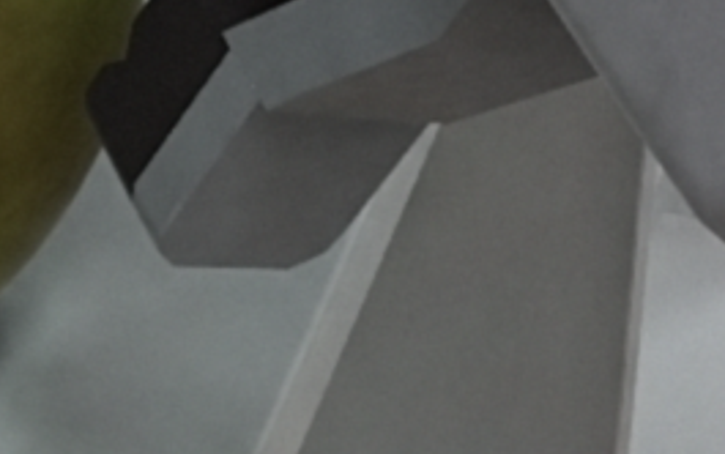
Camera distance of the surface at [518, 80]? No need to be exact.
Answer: 25 centimeters.
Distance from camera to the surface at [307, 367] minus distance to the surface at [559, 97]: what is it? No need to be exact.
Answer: -19 centimeters.
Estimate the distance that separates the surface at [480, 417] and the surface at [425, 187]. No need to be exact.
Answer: 4 centimeters.
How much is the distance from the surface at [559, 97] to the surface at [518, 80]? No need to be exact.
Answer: 26 centimeters.
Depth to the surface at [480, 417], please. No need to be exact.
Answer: 56 centimeters.
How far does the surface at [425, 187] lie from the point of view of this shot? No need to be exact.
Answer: 53 centimeters.
